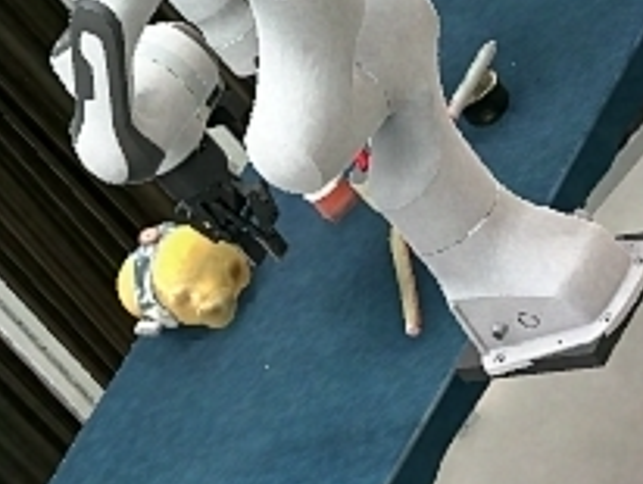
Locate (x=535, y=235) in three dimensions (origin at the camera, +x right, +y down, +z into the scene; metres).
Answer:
(0.216, -0.006, 4.165)

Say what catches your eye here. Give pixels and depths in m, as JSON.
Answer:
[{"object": "yellow plush toy", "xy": [185, 276], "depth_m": 4.663}]

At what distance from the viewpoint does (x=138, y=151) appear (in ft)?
13.709

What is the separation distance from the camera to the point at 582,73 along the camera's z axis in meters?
4.600

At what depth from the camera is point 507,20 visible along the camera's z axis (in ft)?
15.788

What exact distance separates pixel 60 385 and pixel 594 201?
3.662ft

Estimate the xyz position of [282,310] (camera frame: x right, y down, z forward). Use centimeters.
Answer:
(-4.4, 7.7, 464.4)

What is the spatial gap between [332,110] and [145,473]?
692 mm

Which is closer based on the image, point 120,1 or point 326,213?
point 120,1

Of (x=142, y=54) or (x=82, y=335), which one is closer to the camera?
(x=142, y=54)

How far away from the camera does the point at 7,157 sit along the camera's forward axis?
5.069m

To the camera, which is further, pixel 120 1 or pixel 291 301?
pixel 291 301

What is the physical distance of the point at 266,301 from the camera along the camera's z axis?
4685mm

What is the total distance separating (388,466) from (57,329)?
853 mm

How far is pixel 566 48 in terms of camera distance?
466.7 cm

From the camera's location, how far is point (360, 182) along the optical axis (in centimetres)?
467.9

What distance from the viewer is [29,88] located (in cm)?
518.0

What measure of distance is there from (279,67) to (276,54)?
14 millimetres
